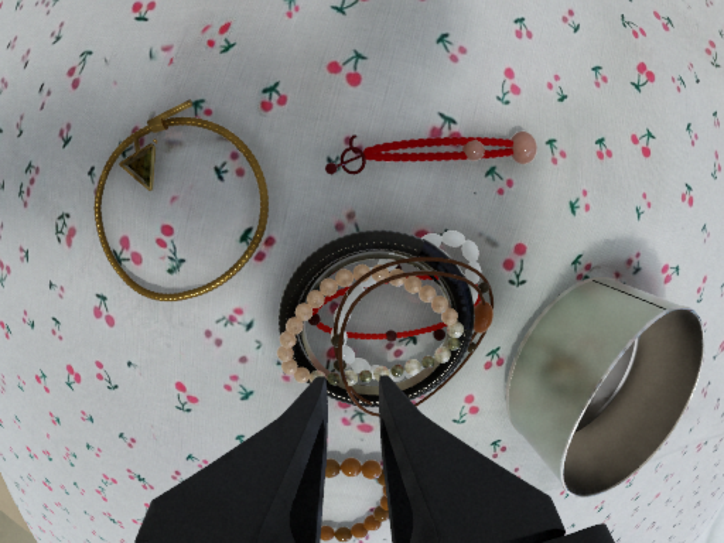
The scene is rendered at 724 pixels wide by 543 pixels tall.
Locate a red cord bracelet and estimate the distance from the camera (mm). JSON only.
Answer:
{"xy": [526, 146], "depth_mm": 120}

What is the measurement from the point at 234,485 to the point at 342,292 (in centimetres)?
9.7

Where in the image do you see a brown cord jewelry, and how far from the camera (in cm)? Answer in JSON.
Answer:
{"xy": [481, 308], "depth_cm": 14.3}

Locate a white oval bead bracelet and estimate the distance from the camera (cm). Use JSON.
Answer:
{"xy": [447, 236], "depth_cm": 13.3}

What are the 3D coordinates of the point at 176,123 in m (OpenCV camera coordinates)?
(-0.070, -0.056, 0.110)

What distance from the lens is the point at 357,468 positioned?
0.505 ft

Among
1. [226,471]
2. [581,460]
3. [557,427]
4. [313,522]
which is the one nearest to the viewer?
[226,471]

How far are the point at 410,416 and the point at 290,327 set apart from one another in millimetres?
64

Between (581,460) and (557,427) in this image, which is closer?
(557,427)

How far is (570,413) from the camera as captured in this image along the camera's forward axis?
10.6 cm

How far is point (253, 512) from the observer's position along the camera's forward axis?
0.04m

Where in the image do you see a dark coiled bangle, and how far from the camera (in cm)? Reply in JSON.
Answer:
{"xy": [395, 238], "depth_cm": 12.4}

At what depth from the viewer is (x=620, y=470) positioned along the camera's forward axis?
5.08 inches

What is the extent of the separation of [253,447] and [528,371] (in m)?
0.12

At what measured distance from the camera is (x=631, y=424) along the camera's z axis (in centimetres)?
14.7

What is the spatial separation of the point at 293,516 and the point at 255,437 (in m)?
0.04

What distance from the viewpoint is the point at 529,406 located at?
0.13m

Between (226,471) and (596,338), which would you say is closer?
(226,471)

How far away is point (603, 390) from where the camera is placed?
165mm

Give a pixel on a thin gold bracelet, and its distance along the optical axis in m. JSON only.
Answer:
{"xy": [144, 157], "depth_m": 0.108}

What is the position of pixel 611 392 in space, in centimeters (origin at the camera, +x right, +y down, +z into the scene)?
(15.3, 7.4, 16.7)

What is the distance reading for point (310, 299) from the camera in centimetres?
12.5

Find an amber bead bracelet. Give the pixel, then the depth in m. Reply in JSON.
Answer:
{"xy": [368, 470], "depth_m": 0.155}
